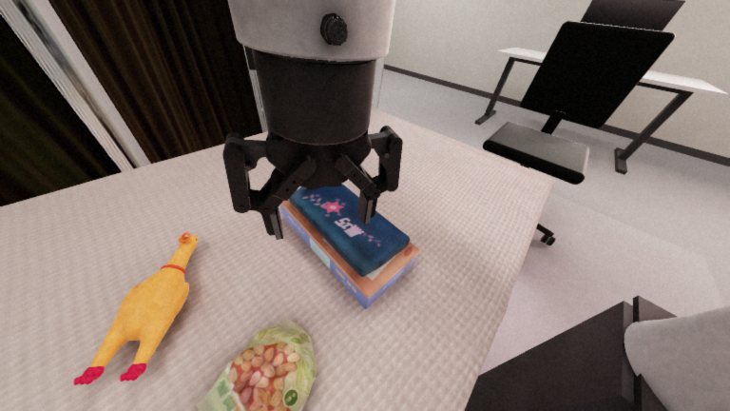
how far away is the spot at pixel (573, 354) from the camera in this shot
33.1 centimeters.
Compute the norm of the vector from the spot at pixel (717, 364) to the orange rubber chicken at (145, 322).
51.3 centimeters.
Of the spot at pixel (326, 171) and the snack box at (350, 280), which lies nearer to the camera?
The spot at pixel (326, 171).
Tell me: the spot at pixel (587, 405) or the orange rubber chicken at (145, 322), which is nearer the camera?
The orange rubber chicken at (145, 322).
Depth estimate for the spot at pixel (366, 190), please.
21.5 centimeters.
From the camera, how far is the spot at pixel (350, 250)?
26.1 centimeters.
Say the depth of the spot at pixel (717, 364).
19.5 centimeters.
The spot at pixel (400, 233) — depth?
28.9 centimeters.
